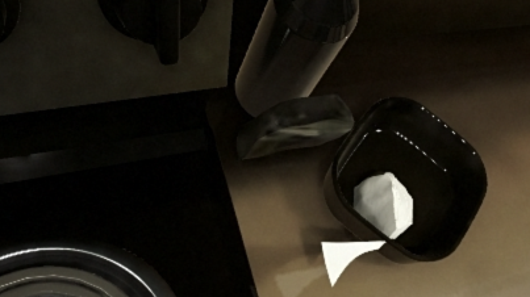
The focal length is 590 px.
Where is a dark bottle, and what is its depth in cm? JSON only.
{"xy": [289, 45], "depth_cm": 41.9}
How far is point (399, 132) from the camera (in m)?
0.568
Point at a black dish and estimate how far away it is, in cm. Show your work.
Position in the image: (438, 210)
Opposite edges: (345, 138), (468, 228)
Apparent size = sqrt((468 - 345)^2 + (228 - 138)^2) = 152 px
Actual size ≈ 13.3 cm
Distance = focal length * actual size / apparent size = 590 * 13.3 / 152 = 51.6 cm
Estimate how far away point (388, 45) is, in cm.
60.7
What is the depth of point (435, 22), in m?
0.609
